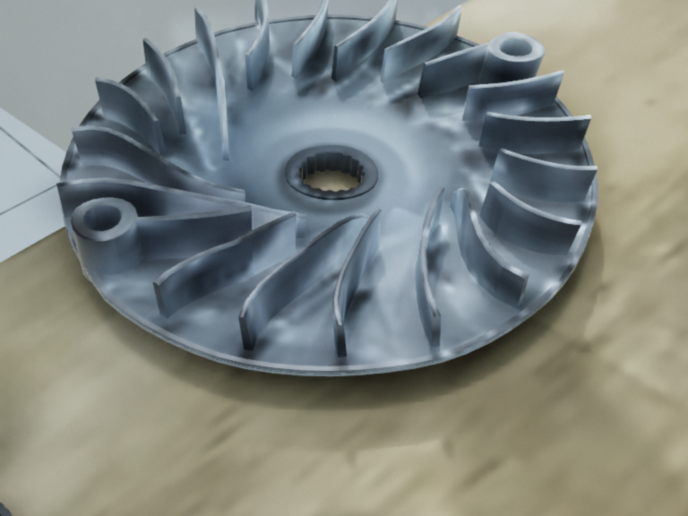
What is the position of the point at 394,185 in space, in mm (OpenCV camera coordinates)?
(12, -17, 223)

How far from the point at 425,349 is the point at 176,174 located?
70 millimetres

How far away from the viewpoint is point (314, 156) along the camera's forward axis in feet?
0.75

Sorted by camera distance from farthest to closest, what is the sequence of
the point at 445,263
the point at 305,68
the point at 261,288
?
1. the point at 305,68
2. the point at 445,263
3. the point at 261,288

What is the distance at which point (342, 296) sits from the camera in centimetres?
18.2

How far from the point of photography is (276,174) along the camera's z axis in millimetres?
225

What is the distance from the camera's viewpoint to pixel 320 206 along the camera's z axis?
21.7cm

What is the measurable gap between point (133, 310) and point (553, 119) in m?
0.10

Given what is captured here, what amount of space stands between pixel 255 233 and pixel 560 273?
0.207 ft

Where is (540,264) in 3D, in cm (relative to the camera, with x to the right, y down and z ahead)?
(4.1, 0.1, 19.8)

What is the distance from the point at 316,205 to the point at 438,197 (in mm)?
32

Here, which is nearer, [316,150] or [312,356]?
[312,356]

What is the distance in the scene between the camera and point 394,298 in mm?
192

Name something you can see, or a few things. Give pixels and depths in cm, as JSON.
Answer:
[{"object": "fan pulley", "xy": [150, 169], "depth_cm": 21.3}]

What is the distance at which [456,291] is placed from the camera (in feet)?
0.63

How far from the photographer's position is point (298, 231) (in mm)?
207

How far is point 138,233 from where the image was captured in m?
0.19

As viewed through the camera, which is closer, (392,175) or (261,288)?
(261,288)
